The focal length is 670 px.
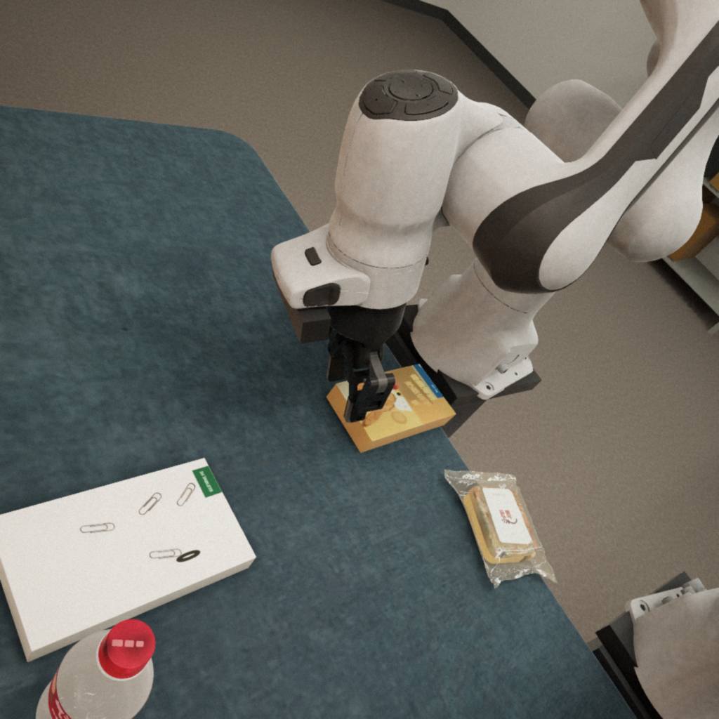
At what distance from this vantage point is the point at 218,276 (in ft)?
2.872

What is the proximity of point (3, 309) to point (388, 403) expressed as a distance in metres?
0.439

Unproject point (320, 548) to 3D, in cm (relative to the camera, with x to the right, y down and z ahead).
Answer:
(-4.0, 19.3, 68.1)

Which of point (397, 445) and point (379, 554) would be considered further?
point (397, 445)

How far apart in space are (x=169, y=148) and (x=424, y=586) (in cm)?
72.8

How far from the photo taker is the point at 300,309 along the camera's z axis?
561 millimetres

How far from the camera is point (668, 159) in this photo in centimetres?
49.4

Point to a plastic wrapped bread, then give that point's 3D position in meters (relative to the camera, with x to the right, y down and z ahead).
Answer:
(495, 538), at (0.155, 0.204, 0.763)

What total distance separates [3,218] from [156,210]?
196 millimetres

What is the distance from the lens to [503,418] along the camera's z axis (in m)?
2.249

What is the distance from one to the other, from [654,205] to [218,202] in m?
0.592

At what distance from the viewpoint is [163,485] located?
617mm

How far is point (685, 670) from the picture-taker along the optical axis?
715 millimetres

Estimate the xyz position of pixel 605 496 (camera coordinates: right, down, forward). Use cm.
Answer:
(82.6, 45.9, 224.3)

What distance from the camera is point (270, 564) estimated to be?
64.2 centimetres

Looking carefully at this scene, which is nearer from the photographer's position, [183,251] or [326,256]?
[326,256]

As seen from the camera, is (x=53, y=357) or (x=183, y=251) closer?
(x=53, y=357)

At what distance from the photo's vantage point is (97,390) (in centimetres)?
67.5
